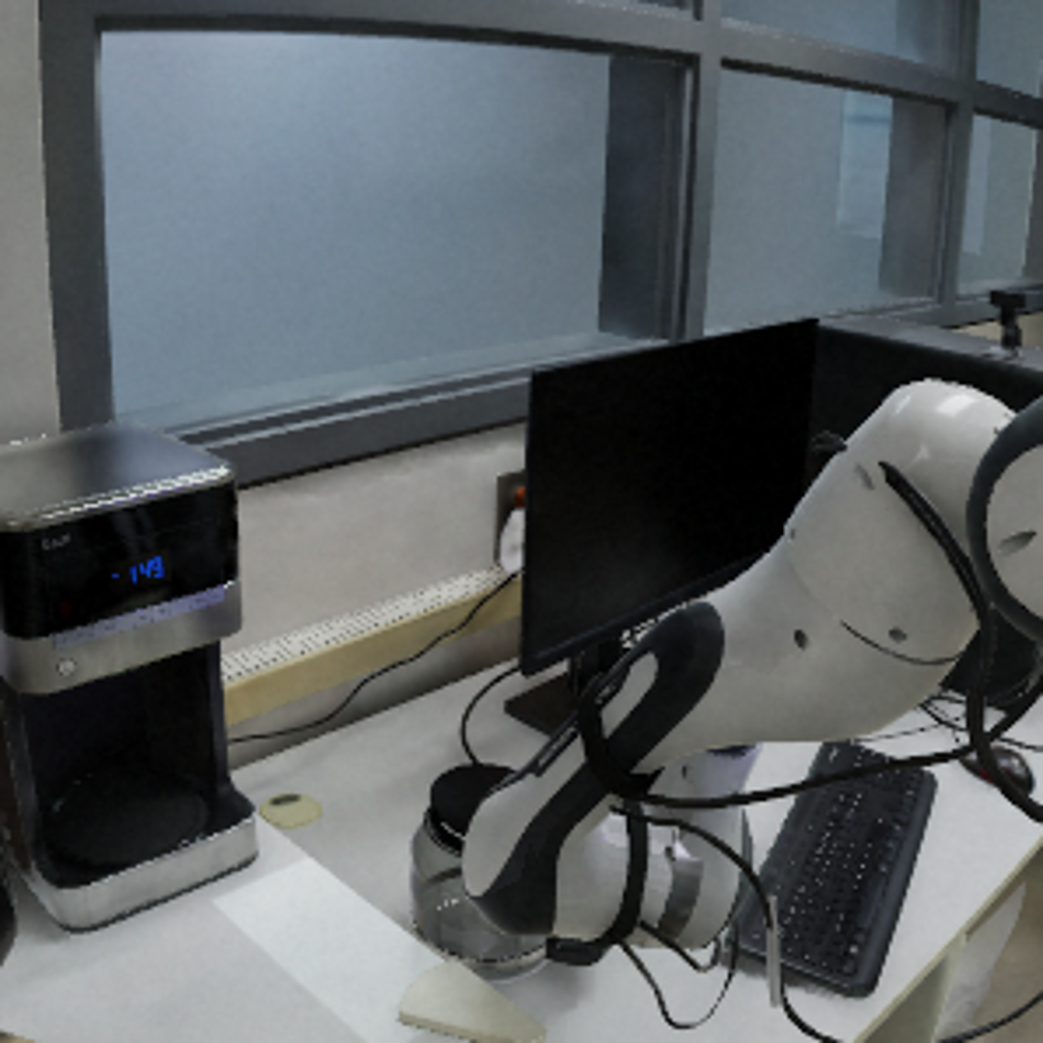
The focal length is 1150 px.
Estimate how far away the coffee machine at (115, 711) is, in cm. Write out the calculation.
Real size ≈ 39.9 cm
Edges: (75, 431), (144, 909)
Size in the image = √((144 - 75)² + (909 - 431)²) = 483 px
Depth = focal length × real size / size in the image = 1150 × 39.9 / 483 = 95.0 cm
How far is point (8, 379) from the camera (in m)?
0.947
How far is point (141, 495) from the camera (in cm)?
80.6
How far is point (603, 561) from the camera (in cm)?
126.4
